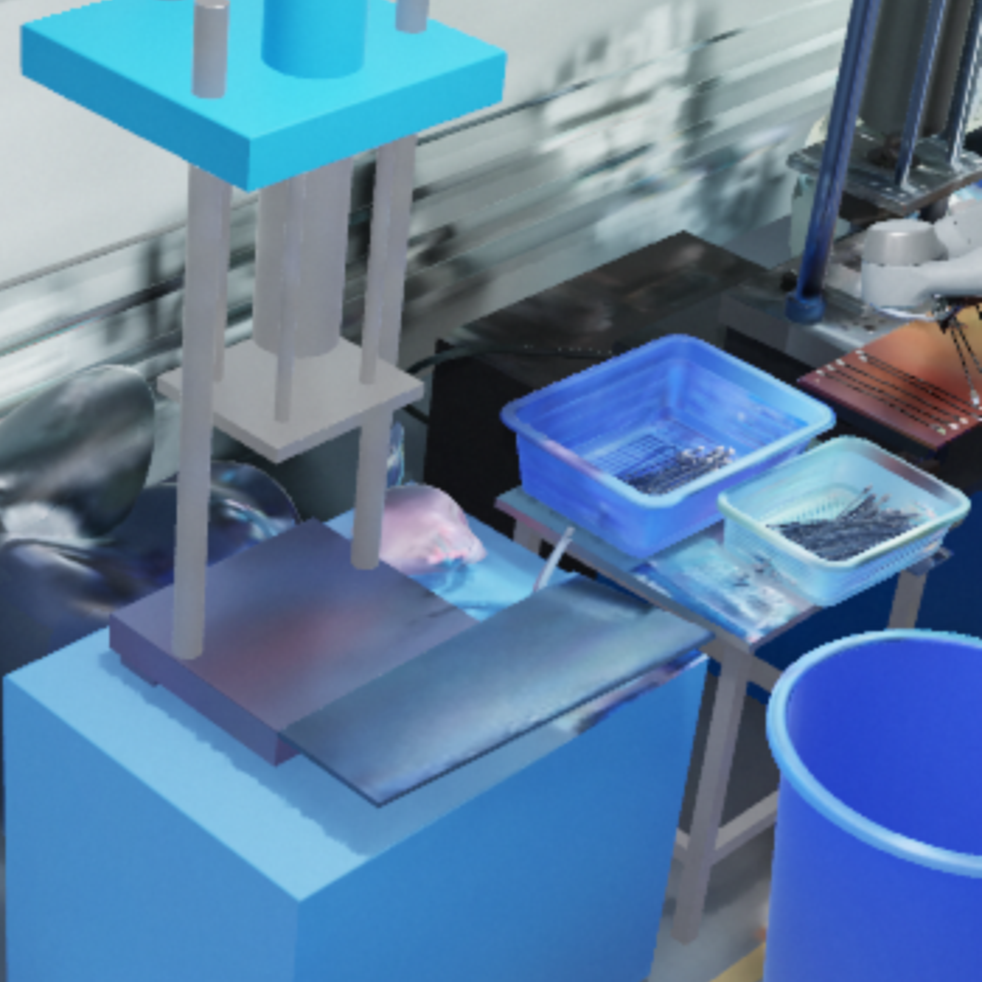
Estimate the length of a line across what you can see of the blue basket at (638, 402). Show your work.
Real size: about 45.1 cm
Edges: (536, 498), (788, 386)
Size in the image = sqrt((788 - 536)^2 + (498 - 386)^2) = 276 px
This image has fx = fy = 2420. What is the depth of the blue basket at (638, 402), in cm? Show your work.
Distance from the camera = focal length * real size / size in the image = 2420 * 45.1 / 276 = 395.4 cm
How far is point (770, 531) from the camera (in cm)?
356.2
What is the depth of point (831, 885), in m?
3.329
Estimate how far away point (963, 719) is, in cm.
361.5
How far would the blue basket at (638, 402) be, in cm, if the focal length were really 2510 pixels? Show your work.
Distance from the camera = focal length * real size / size in the image = 2510 * 45.1 / 276 = 410.1 cm
